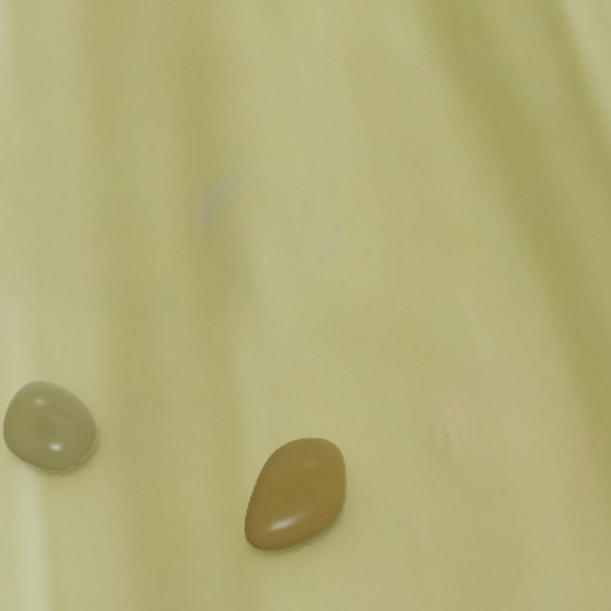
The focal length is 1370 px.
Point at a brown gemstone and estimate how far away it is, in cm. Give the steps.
Pixel: (282, 513)
Endpoints: (281, 549), (318, 438)
Size in the image = sqrt((318 - 281)**2 + (549 - 438)**2) = 117 px
Actual size ~ 1.9 cm
Distance from the camera = focal length * actual size / size in the image = 1370 * 1.9 / 117 = 22.2 cm
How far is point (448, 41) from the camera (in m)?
0.281
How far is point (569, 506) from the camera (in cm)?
22.4
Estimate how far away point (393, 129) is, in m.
0.267
